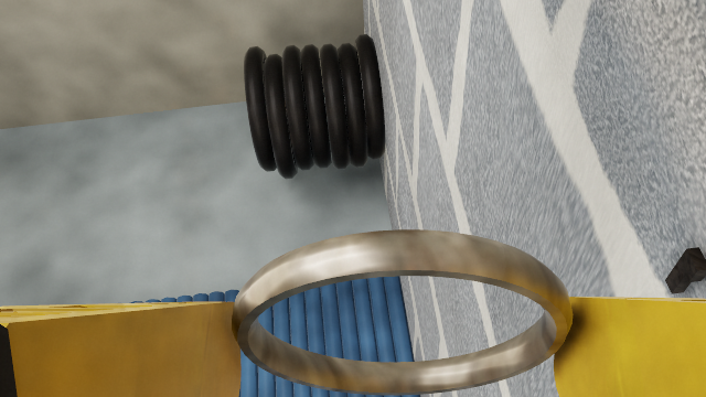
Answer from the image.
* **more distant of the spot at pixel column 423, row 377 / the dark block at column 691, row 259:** the dark block at column 691, row 259
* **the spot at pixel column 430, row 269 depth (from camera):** 7cm
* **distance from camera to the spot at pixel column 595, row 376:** 9cm
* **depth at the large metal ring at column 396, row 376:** 11cm
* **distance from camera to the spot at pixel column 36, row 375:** 4cm
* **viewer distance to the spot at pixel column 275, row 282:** 8cm
